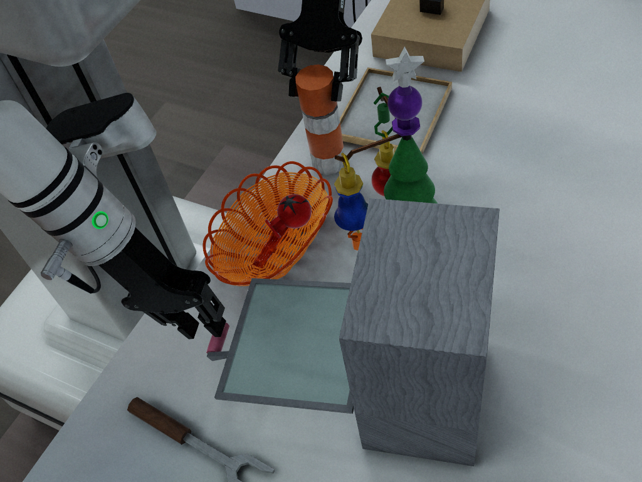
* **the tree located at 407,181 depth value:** 72.9 centimeters
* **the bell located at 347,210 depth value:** 74.4 centimeters
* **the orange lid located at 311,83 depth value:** 80.6 centimeters
